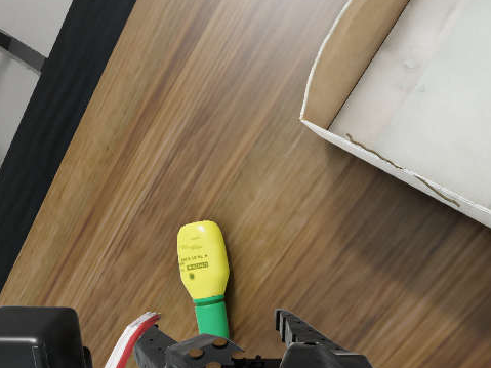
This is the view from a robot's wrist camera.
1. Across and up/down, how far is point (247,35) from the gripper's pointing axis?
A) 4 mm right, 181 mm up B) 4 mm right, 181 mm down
A
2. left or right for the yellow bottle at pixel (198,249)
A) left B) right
A
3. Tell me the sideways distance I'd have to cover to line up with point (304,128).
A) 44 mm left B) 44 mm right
B
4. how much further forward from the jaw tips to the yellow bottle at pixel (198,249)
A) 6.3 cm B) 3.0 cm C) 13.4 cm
A
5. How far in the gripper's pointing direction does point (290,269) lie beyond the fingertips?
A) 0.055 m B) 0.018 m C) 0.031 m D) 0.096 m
A
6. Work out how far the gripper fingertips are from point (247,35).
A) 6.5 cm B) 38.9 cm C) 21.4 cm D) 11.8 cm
C
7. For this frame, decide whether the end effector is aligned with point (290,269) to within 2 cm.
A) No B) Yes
A
